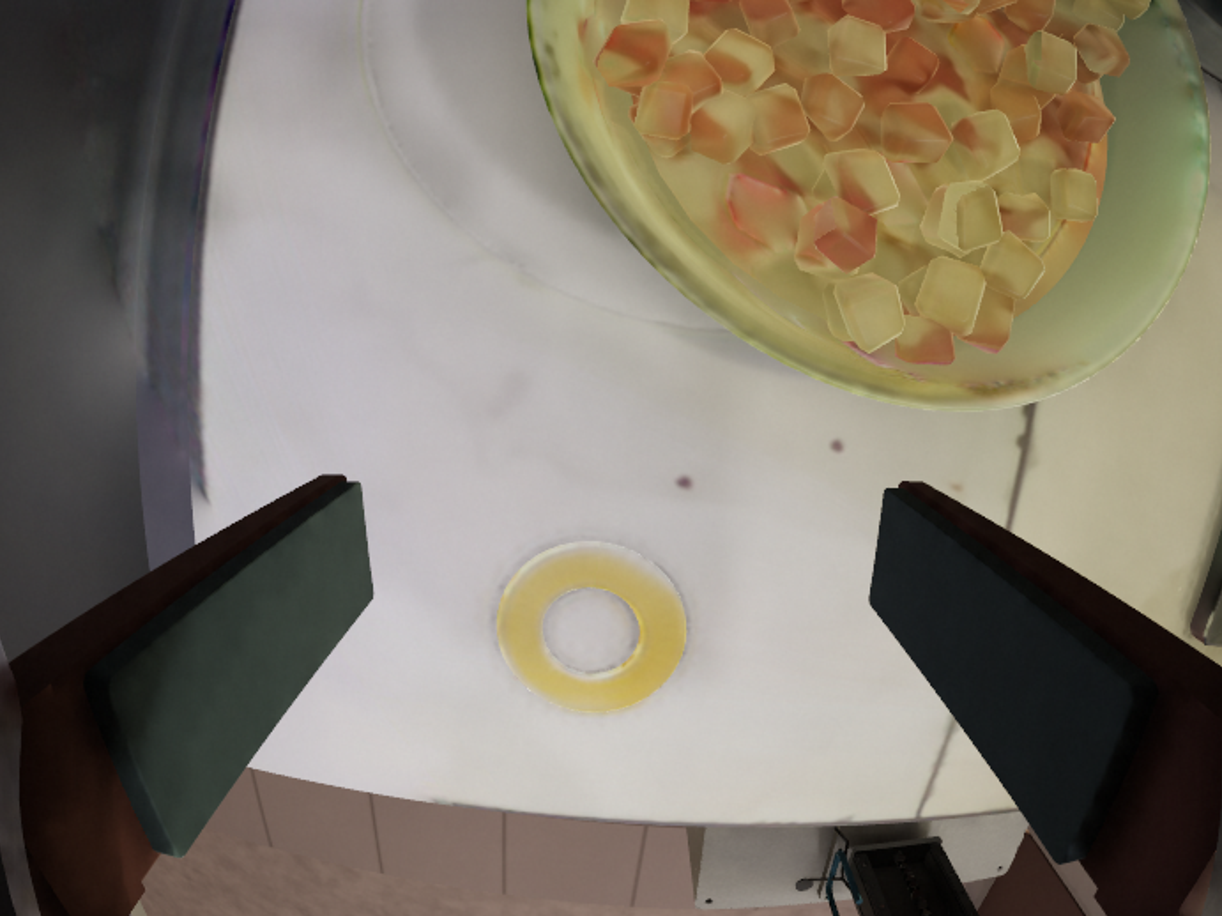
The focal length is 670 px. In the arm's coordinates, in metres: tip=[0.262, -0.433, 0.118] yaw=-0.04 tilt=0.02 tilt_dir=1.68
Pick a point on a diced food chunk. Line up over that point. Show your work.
Diced food chunk: pixel (637, 62)
Spot straight below the gripper: (624, 418)
Offset right in the image ≈ 0.001 m
Offset up in the image ≈ 0.103 m
Image right, in the arm's axes = (cos(yaw), sin(yaw)) = (cos(-0.04), sin(-0.04)) = (0.999, -0.040)
Image up, in the arm's axes = (-sin(yaw), cos(yaw)) = (0.040, 0.999)
Move = offset right × image right + offset up × image up = 0.001 × (0.999, -0.040) + 0.103 × (0.040, 0.999) = (0.005, 0.103) m
New position = tip + move = (0.262, -0.433) + (0.005, 0.103) = (0.267, -0.330) m
Length of the move = √(0.005² + 0.103²) = 0.103 m
Lined up before the move (within 0.02 m)? 0.103 ≥ 0.02, so no
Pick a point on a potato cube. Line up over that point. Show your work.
Potato cube: pixel (961, 221)
Spot straight below the gripper: (624, 418)
Offset right in the image ≈ 0.091 m
Offset up in the image ≈ 0.067 m
Image right, in the arm's axes = (cos(yaw), sin(yaw)) = (cos(-0.04), sin(-0.04)) = (0.999, -0.040)
Image up, in the arm's axes = (-sin(yaw), cos(yaw)) = (0.040, 0.999)
Move = offset right × image right + offset up × image up = 0.091 × (0.999, -0.040) + 0.067 × (0.040, 0.999) = (0.094, 0.063) m
New position = tip + move = (0.262, -0.433) + (0.094, 0.063) = (0.356, -0.370) m
Length of the move = √(0.094² + 0.063²) = 0.113 m
Lined up before the move (within 0.02 m)? 0.113 ≥ 0.02, so no
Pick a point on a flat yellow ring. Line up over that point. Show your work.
Flat yellow ring: pixel (517, 609)
Spot straight below the gripper: (624, 418)
Offset right in the image ≈ -0.038 m
Offset up in the image ≈ -0.070 m
Image right, in the arm's axes = (cos(yaw), sin(yaw)) = (cos(-0.04), sin(-0.04)) = (0.999, -0.040)
Image up, in the arm's axes = (-sin(yaw), cos(yaw)) = (0.040, 0.999)
Move = offset right × image right + offset up × image up = -0.038 × (0.999, -0.040) + (-0.070) × (0.040, 0.999) = (-0.041, -0.068) m
New position = tip + move = (0.262, -0.433) + (-0.041, -0.068) = (0.221, -0.501) m
Length of the move = √((-0.041)² + (-0.068)²) = 0.079 m
Lined up before the move (within 0.02 m)? 0.079 ≥ 0.02, so no
